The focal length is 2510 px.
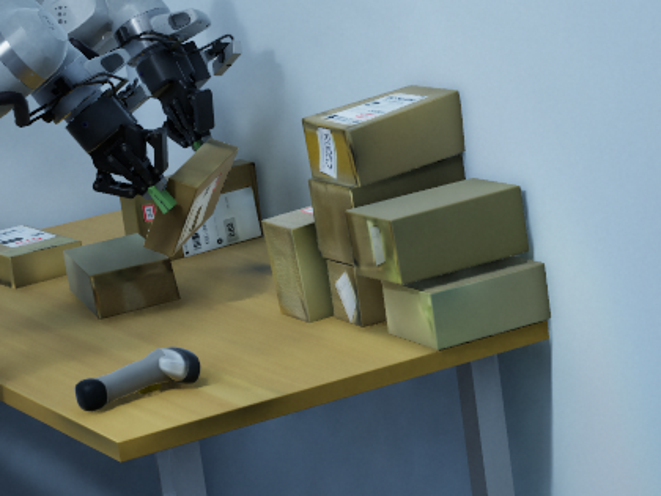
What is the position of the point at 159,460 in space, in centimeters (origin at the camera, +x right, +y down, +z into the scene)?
(-20.7, 25.7, 304.1)

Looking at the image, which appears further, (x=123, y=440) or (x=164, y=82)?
(x=164, y=82)

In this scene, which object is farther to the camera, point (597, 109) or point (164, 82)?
point (164, 82)

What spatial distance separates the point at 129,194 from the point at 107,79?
16.2 cm

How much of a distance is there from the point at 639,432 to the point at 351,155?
503mm

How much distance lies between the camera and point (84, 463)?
421.4 cm

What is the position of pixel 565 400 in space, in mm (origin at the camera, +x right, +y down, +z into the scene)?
(297, 193, 3170)

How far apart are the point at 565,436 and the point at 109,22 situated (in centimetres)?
90.1

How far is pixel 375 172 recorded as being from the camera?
3.182 metres

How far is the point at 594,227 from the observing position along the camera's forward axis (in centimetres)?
302.1

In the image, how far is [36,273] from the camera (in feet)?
12.236

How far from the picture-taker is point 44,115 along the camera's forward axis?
10.744 ft

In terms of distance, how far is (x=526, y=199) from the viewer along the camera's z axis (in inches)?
123.70

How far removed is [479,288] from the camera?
3098 mm

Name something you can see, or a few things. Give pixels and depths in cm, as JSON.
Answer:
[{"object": "brown box", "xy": [195, 175], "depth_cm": 336.3}, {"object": "grey barcode scanner", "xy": [159, 369], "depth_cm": 306.4}]

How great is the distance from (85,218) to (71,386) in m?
1.028

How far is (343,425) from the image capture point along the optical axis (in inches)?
147.25
